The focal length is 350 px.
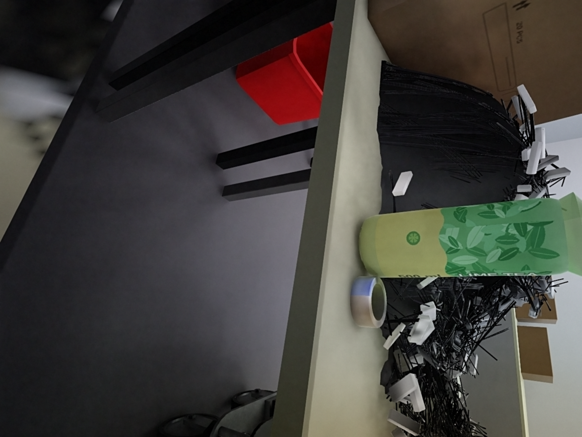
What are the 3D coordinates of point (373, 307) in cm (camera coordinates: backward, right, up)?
(-34.1, 8.1, -8.8)

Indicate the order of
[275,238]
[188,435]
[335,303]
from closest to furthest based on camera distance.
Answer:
1. [335,303]
2. [188,435]
3. [275,238]

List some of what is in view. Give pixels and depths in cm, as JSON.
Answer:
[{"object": "green drink bottle", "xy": [439, 249], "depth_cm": 29.1}]

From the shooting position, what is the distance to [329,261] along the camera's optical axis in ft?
0.950

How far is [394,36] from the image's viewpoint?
0.454 metres

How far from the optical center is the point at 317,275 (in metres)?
0.277

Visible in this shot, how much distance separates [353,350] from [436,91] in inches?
12.90

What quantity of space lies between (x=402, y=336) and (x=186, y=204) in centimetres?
86.5

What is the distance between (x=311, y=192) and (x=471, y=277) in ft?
0.750

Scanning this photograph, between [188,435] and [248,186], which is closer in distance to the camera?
[188,435]

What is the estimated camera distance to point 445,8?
41.1cm

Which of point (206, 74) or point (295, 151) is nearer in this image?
point (206, 74)

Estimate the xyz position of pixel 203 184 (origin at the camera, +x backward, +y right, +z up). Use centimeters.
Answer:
(-117.2, -29.5, 11.6)

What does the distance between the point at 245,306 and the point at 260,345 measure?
17.9 cm

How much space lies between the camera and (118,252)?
2.970 ft

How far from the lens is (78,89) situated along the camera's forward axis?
860mm

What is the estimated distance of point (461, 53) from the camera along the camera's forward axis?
47.4 centimetres

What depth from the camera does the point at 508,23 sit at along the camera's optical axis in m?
0.424
